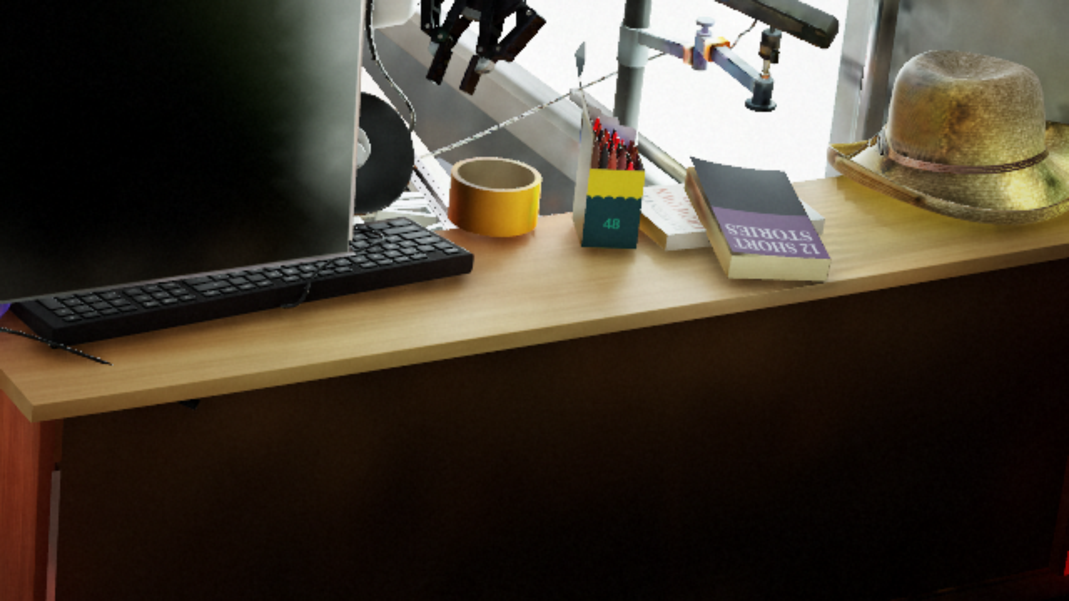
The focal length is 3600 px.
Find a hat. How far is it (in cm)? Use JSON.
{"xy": [986, 112], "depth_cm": 372.8}
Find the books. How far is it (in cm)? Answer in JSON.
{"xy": [735, 201], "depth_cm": 358.8}
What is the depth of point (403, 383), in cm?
339.1
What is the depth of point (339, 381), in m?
3.353
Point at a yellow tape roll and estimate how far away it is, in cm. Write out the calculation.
Position in the image: (481, 206)
Edges: (449, 193), (539, 200)
Apparent size = √((539 - 449)² + (200 - 193)²) = 90 px
Real size ≈ 8.9 cm
Distance = focal length × real size / apparent size = 3600 × 8.9 / 90 = 356.0 cm
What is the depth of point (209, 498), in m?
3.334
